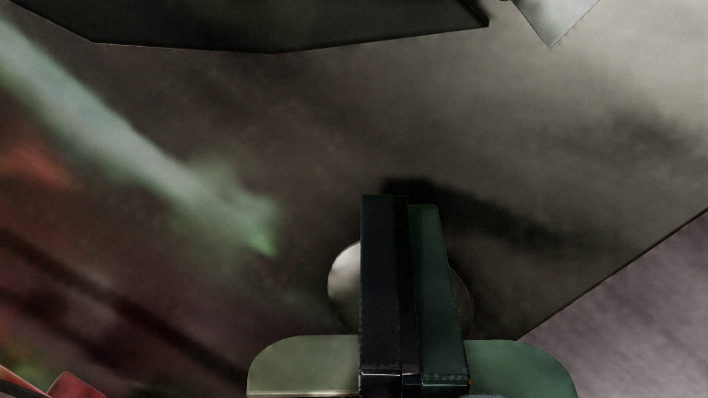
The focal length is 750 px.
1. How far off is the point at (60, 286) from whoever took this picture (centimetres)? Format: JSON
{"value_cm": 14.0}
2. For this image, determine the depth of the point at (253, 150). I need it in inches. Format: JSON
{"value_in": 4.6}
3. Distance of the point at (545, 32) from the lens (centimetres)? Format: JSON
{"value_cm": 9.9}
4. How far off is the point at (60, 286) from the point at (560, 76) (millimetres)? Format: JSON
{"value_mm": 96}
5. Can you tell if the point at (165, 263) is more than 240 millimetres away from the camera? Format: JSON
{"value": false}
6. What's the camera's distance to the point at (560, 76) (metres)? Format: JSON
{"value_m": 0.102}
